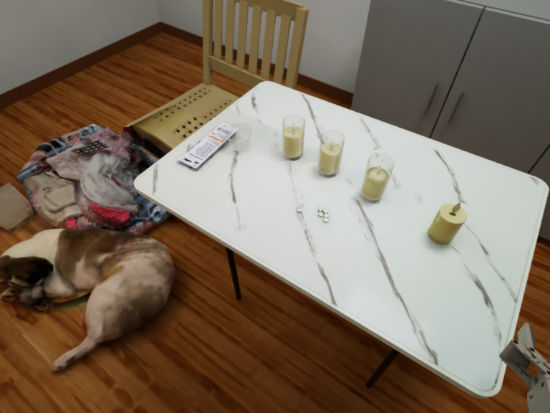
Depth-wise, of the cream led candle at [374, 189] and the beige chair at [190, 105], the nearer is the cream led candle.
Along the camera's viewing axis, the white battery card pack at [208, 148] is 2.9 feet out.
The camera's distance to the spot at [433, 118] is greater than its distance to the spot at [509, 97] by 0.7 feet.
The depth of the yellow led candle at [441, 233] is 2.2 feet.
